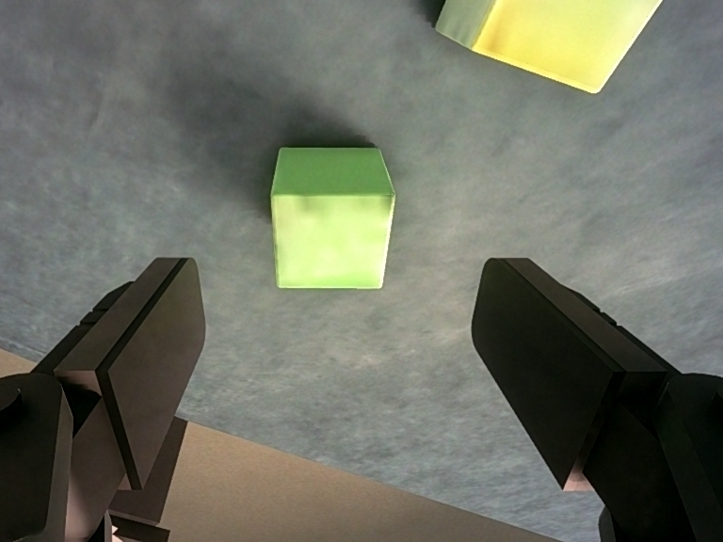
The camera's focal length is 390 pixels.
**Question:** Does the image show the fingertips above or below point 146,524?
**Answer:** Above

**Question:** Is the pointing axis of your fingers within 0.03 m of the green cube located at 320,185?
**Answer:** Yes

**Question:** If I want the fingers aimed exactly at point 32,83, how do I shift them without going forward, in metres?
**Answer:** Left: 0.095 m; up: 0.041 m

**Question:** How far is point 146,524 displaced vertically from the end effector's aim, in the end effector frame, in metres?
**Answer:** Down: 0.314 m

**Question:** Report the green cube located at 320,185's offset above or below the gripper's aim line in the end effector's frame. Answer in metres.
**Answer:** Up: 0.015 m

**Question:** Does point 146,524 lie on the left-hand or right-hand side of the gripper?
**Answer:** Left

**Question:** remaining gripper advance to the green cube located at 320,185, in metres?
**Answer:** 0.039 m

